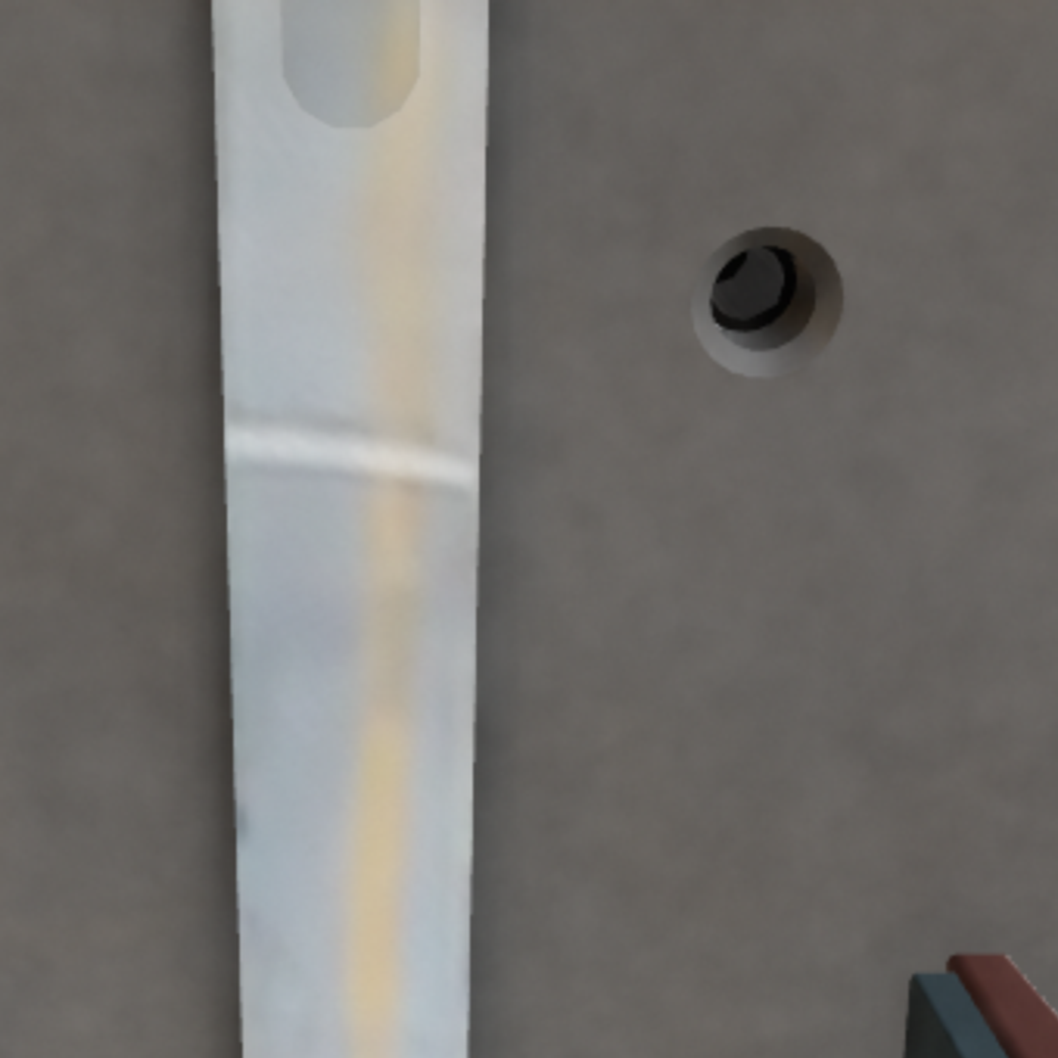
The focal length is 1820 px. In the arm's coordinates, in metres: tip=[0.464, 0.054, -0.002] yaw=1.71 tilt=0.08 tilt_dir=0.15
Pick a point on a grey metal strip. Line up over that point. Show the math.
Grey metal strip: at (318, 318)
Spot straight below the gripper: (406, 859)
Error right in the image: about -0.008 m
Error up in the image: about 0.051 m
Image right, in the arm's axes = (cos(yaw), sin(yaw)) = (cos(1.71), sin(1.71)) = (-0.139, 0.990)
Image up, in the arm's axes = (-sin(yaw), cos(yaw)) = (-0.990, -0.139)
Move = error right * image right + error up * image up = -0.008 * (-0.139, 0.990) + 0.051 * (-0.990, -0.139) = (-0.049, -0.015) m
Target = tip + move = (0.464, 0.054) + (-0.049, -0.015) = (0.415, 0.039) m
Length of the move = sqrt((-0.049)^2 + (-0.015)^2) = 0.051 m
Already lined up (within 0.02 m)? 0.051 >= 0.02, so no
